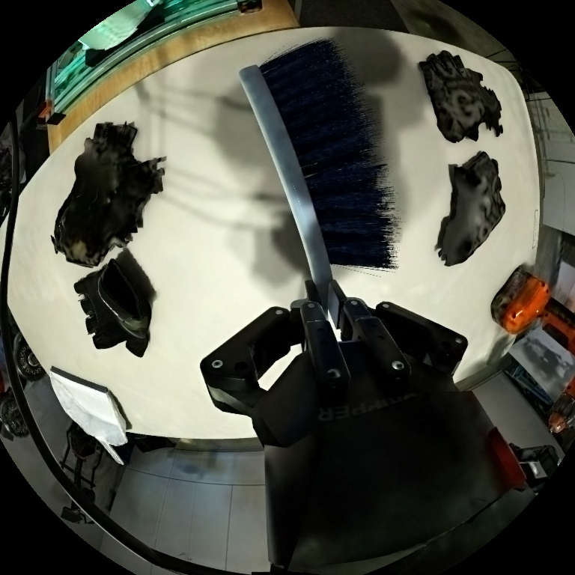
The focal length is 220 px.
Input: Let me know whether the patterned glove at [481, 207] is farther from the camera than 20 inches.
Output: no
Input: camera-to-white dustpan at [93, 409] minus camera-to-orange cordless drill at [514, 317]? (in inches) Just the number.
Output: 5.9
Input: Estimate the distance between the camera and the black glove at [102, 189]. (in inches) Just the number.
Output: 6.6
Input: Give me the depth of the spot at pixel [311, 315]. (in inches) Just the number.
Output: 4.6
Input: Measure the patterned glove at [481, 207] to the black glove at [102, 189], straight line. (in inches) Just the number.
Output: 17.5
